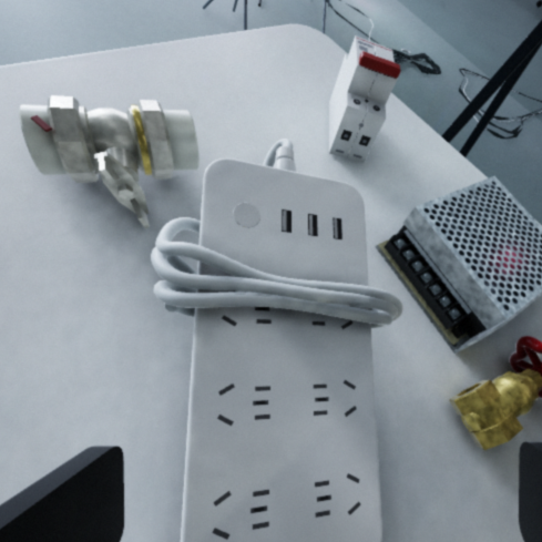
**Say the depth of the white power strip at 300,389.**
5.9 in

**Tell me how far into the scene the silver metal power supply at 459,237 sits, measured from the camera.**
8.9 in

**With the brass valve at 497,402 as zero, what's the depth of pixel 443,271?**
1.9 in

**Compute the depth of the small white block at 356,136 in camera coordinates.**
11.4 in

**For my depth test, please say which of the silver metal pipe fitting at 171,137 and pixel 349,299 is the farther object.**
the silver metal pipe fitting at 171,137

**Tell me how far into the scene pixel 267,354 sits, measured from the camera.**
5.9 in

**Give me the depth of pixel 435,283.**
9.2 in

